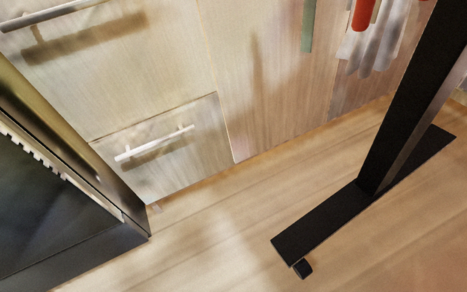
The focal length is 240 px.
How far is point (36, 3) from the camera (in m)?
0.327
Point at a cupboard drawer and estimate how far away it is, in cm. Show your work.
Location: (189, 151)
Endpoints: (116, 173), (226, 129)
Span in pixels = sqrt((226 - 116)**2 + (173 - 129)**2) = 118 px
Real span ~ 30.0 cm
Distance from the camera = focal length * real span / span in pixels = 240 * 30.0 / 118 = 61.0 cm
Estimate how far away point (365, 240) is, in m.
0.686
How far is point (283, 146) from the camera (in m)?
0.937
